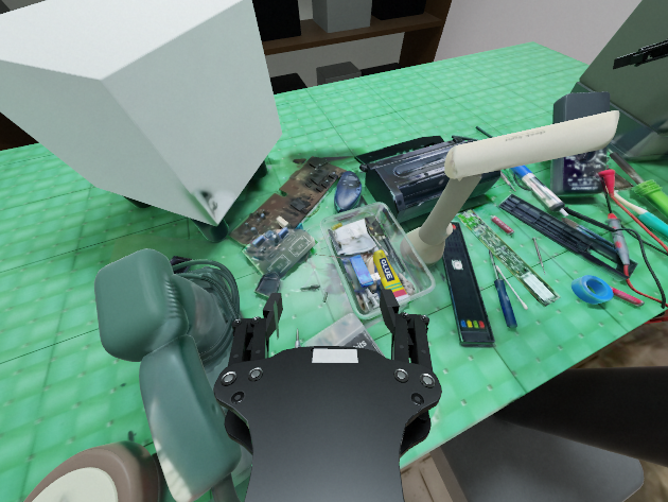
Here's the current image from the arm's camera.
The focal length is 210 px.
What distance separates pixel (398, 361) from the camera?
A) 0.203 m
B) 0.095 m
B
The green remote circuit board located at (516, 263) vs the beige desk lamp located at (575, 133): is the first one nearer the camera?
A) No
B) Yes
A
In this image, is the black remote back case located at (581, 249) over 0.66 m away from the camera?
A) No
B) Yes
A
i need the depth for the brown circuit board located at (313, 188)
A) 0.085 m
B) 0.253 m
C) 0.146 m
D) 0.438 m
D
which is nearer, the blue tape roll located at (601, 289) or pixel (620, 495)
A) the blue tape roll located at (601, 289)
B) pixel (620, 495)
A
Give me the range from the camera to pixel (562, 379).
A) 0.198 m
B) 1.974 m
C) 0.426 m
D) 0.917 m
C
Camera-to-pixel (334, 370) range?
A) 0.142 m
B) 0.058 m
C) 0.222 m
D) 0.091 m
D
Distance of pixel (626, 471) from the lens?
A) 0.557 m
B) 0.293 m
A
